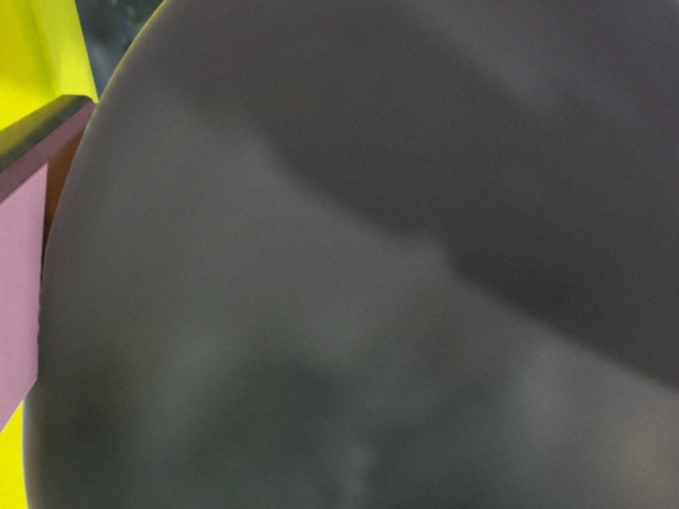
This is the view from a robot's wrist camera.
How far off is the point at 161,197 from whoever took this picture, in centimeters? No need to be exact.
6 centimeters
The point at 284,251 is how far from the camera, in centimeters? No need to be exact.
6 centimeters
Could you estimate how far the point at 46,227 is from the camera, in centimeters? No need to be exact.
7 centimeters
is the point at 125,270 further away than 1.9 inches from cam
yes
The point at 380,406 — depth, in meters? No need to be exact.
0.06 meters
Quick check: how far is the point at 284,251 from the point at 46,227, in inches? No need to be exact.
1 inch
